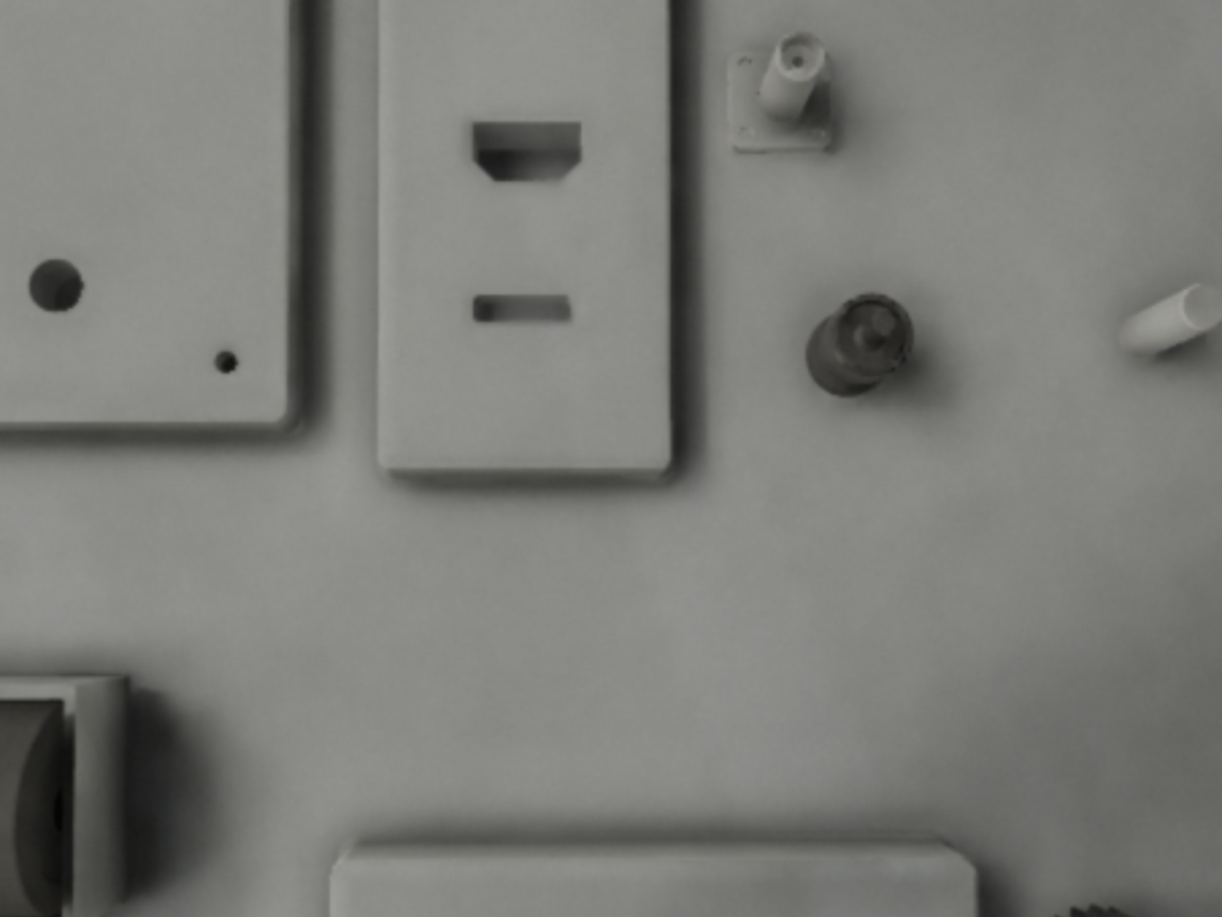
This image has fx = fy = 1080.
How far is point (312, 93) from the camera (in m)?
0.193
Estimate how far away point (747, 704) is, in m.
0.189
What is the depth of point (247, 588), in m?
0.190
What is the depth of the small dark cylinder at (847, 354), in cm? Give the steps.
Real size: about 1.9 cm
Edges: (816, 382), (902, 307)
Apparent size = sqrt((902 - 816)^2 + (382 - 307)^2) = 114 px
Distance = focal length * real size / apparent size = 1080 * 1.9 / 114 = 18.0 cm
